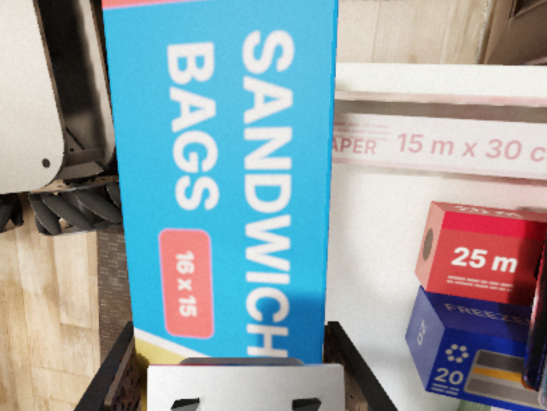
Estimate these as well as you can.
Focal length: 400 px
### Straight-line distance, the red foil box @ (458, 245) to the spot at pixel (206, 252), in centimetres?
around 26 centimetres

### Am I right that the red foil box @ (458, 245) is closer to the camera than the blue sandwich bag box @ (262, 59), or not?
no

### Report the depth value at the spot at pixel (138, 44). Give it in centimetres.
around 11 centimetres

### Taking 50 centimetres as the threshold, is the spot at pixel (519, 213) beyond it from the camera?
no

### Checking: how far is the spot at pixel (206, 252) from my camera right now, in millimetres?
around 121 millimetres

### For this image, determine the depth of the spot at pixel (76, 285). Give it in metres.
around 0.86 metres

